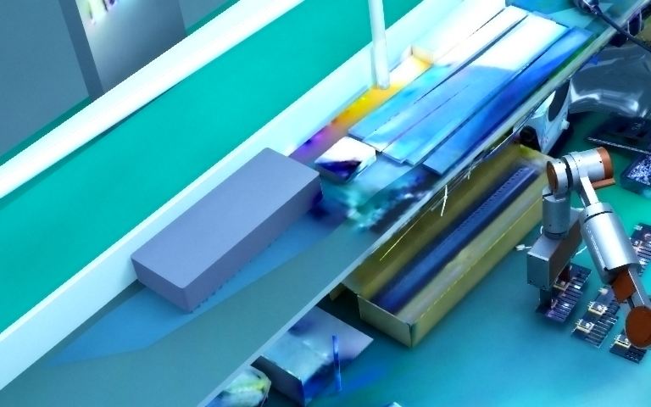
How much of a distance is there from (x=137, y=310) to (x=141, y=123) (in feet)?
1.763

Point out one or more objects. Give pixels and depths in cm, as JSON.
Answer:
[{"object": "long flat shiny strip", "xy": [476, 46], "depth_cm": 245.9}, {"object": "finished heat sink", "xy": [564, 306], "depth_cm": 226.0}, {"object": "long blue strip", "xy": [542, 66], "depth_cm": 238.1}]

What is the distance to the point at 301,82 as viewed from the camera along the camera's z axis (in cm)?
245.5

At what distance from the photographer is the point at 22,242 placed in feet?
7.159

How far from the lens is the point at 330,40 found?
2560mm

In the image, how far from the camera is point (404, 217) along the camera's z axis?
2128 millimetres

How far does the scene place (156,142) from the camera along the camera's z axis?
2.362 metres

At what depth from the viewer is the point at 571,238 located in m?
2.194

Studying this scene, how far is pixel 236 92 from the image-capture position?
96.68 inches

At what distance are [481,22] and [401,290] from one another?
2.071ft

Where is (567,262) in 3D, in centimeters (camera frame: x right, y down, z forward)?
(46.7, 11.4, 221.9)

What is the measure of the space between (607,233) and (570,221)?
17.4 cm

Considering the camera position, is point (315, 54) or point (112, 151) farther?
point (315, 54)

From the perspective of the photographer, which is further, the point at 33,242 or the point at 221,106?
the point at 221,106

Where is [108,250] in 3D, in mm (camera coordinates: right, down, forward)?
(-378, 82, 2006)

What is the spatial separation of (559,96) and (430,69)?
33.1 centimetres

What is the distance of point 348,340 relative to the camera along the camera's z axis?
2.298 metres

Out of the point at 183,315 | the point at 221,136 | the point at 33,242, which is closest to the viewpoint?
the point at 183,315
